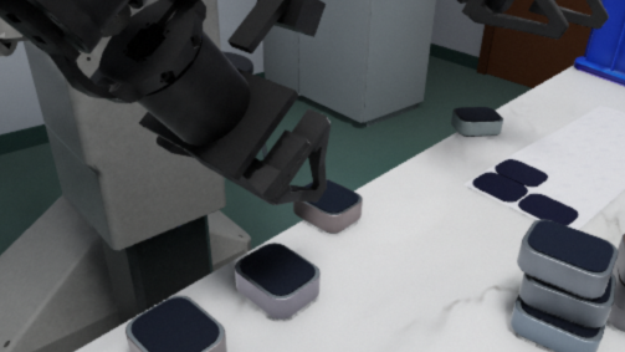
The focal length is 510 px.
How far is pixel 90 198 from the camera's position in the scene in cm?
67.3

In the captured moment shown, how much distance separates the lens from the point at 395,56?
2.300 meters

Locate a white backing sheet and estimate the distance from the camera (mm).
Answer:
[575,179], 542 mm

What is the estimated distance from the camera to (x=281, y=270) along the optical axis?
1.261ft

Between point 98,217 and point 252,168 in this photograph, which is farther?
point 98,217

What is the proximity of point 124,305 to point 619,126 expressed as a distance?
76.2 cm

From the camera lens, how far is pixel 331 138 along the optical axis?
2.289m

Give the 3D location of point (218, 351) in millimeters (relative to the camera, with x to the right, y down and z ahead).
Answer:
(-59, 109, 330)

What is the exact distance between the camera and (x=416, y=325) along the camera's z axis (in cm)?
36.8

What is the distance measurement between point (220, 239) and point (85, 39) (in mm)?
813

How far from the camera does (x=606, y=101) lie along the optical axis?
2.459 feet

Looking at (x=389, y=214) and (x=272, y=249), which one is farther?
(x=389, y=214)

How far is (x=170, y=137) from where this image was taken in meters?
0.345

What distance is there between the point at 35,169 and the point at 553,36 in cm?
203.2

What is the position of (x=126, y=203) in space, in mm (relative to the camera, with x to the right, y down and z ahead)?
(-227, 33, 645)

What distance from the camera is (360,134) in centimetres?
232.7

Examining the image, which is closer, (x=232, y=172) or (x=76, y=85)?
(x=76, y=85)

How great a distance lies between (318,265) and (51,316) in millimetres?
618
